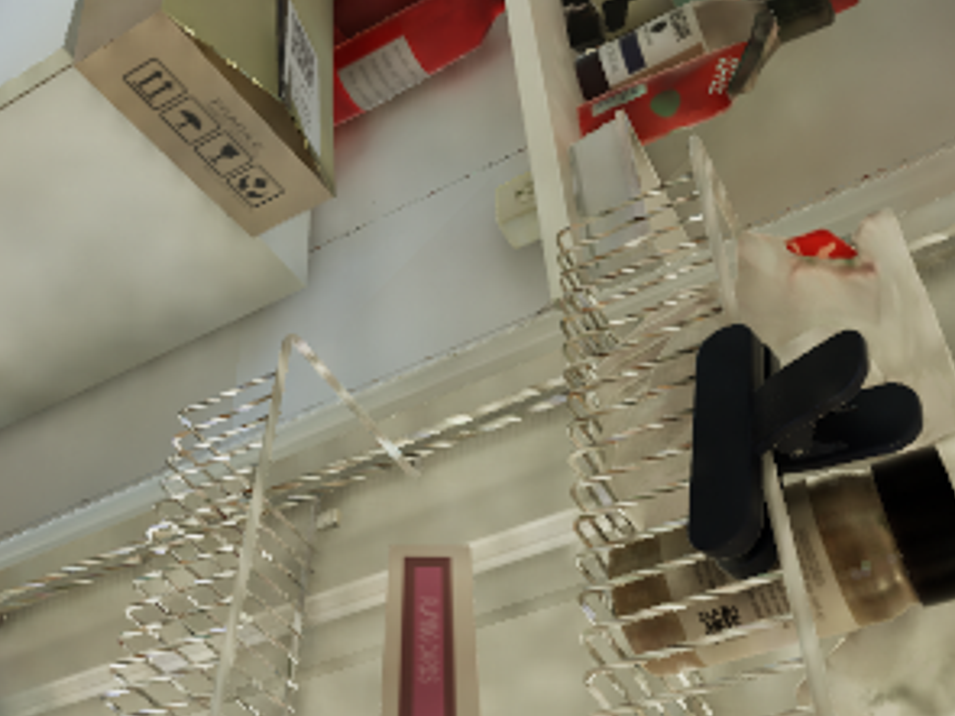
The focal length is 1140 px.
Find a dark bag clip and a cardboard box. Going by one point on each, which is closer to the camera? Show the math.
Dark bag clip: at (836, 422), depth ~ 32.2 cm
Cardboard box: at (241, 30), depth ~ 112.5 cm
Compare the depths: 32.2 < 112.5
Closer to the camera: dark bag clip
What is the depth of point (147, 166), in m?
1.211
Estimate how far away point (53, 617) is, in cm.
68.7
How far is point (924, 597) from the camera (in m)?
0.316
